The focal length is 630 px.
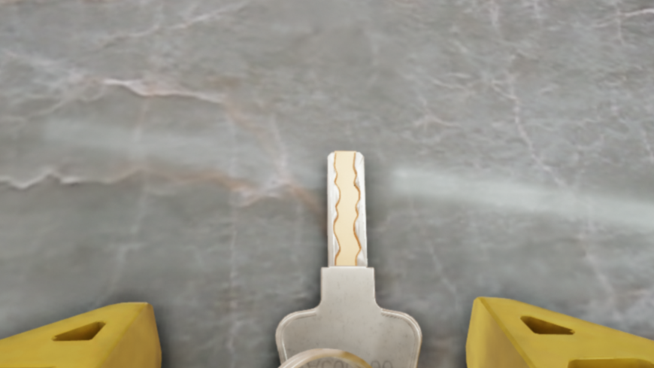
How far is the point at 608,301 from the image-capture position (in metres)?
0.108

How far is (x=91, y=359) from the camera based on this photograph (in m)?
0.075

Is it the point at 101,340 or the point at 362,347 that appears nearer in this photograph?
the point at 101,340

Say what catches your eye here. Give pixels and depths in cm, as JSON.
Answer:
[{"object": "silver key", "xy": [341, 338], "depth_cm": 10.2}]

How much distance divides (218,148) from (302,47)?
28mm

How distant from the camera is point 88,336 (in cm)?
8.5

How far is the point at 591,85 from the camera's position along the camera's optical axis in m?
0.127

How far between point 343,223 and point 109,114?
1.98 inches

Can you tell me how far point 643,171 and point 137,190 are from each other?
0.094m

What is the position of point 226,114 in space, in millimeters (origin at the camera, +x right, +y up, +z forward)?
(-19, 13, 122)

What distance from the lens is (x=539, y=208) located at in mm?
115

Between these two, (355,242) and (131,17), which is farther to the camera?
(131,17)

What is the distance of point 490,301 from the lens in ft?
0.295

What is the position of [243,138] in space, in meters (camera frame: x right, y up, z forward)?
(-0.016, 0.009, 0.120)

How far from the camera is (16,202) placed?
0.114m

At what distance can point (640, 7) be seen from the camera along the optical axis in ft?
0.443

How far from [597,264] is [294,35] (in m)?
0.073
